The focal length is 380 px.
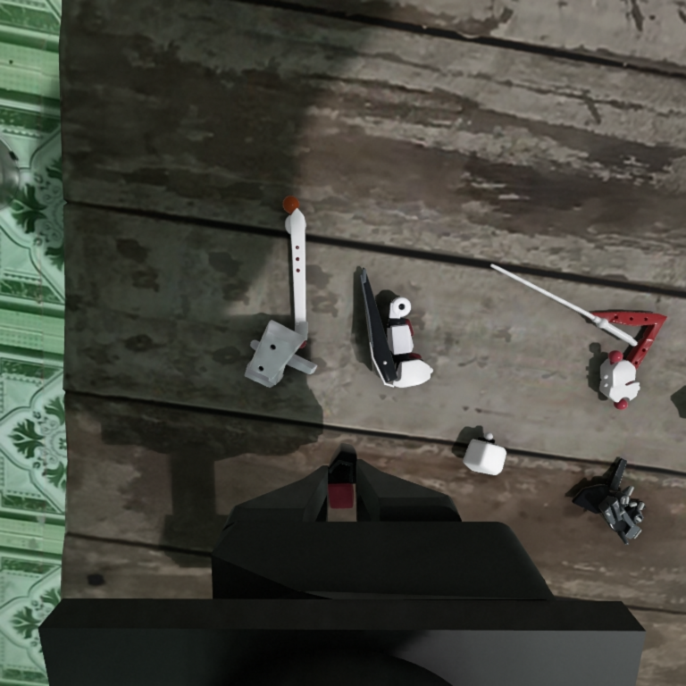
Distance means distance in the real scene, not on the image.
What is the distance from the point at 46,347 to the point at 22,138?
0.249 m

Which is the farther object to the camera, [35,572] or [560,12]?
[35,572]

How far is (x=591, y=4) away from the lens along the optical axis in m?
0.168

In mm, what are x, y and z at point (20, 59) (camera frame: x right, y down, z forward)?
(-363, -320, 426)

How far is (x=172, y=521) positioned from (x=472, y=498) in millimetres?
171

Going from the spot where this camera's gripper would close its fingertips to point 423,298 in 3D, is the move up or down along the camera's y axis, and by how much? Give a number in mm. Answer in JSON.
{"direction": "up", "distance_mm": 82}

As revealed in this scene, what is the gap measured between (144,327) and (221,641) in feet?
0.538

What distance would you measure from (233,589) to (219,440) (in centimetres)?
13.1

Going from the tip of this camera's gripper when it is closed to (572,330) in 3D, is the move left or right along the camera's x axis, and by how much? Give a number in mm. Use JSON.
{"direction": "right", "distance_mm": 119}

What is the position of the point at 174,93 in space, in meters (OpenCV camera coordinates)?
(-0.077, -0.115, 0.173)

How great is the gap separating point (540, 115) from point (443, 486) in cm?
19.4

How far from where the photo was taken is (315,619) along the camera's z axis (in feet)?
0.214

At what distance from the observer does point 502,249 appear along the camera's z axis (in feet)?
0.616

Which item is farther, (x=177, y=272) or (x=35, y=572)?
(x=35, y=572)

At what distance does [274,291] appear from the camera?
191 mm

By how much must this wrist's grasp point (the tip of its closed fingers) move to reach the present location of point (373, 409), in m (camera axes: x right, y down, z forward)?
(0.017, -0.024, 0.034)

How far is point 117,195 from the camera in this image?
0.181 meters

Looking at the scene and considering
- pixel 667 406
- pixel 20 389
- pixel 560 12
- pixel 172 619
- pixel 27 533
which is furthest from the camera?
pixel 27 533

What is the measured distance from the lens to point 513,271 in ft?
0.623

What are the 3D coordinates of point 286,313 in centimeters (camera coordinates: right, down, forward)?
(-2.9, -1.5, 19.3)

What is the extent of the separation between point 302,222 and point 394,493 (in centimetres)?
12.9

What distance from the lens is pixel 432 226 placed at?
0.185 metres

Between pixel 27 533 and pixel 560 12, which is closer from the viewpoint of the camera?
pixel 560 12

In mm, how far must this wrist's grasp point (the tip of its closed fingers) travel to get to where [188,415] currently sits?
91

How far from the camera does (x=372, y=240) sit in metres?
0.187

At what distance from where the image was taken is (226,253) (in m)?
0.187

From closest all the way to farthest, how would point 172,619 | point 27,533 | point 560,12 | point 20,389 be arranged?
point 172,619, point 560,12, point 20,389, point 27,533
